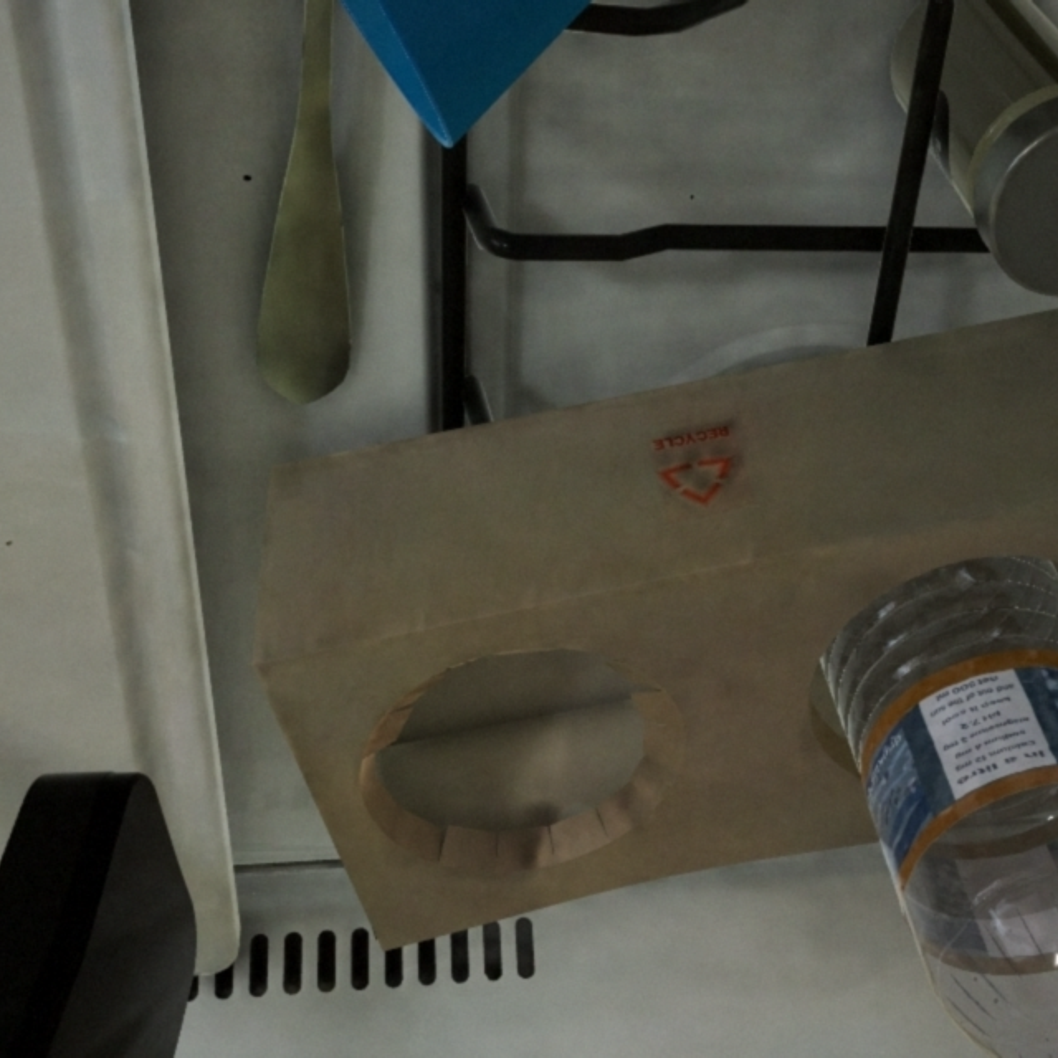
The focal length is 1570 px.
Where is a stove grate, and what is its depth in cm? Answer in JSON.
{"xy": [714, 237], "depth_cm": 39.6}
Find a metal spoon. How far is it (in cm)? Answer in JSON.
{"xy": [311, 311], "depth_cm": 40.9}
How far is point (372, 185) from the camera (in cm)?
39.7
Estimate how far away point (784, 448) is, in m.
0.384
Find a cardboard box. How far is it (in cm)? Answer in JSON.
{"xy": [450, 589], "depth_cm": 36.2}
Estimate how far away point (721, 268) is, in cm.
45.4
